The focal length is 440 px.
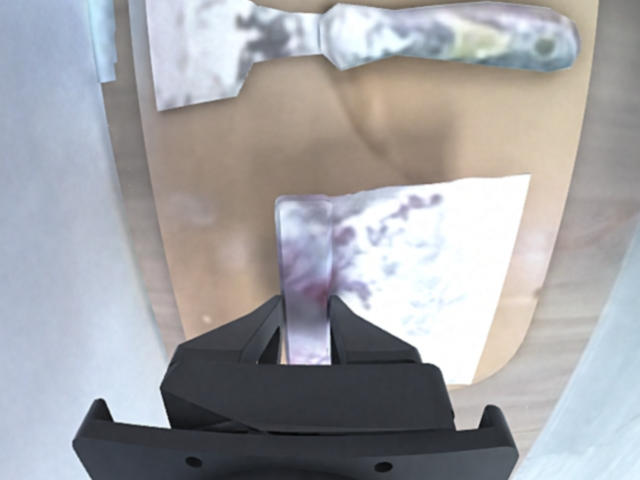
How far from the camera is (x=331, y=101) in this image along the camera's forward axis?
0.641 ft

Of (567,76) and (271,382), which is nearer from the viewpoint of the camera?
(271,382)

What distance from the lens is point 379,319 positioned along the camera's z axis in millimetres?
193

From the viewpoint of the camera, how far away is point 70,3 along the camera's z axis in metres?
0.15

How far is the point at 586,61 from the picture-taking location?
0.18 m

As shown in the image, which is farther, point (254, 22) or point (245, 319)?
point (254, 22)

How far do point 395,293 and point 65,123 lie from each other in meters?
0.16

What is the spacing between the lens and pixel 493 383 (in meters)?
0.30

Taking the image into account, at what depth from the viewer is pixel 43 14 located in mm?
137

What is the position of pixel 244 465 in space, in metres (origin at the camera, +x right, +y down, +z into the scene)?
(-0.016, 0.047, 0.083)

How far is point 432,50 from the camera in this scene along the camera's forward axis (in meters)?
0.17

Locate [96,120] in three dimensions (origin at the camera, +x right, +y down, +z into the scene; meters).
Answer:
(-0.109, -0.058, 0.192)

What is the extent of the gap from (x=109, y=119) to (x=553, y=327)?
0.30 meters

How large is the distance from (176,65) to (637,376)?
1.366 feet

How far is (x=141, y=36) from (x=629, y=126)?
25.4cm

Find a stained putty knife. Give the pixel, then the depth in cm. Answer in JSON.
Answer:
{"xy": [188, 59], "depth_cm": 18.2}

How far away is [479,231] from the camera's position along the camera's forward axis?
16.8 cm

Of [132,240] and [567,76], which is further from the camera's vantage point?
[132,240]
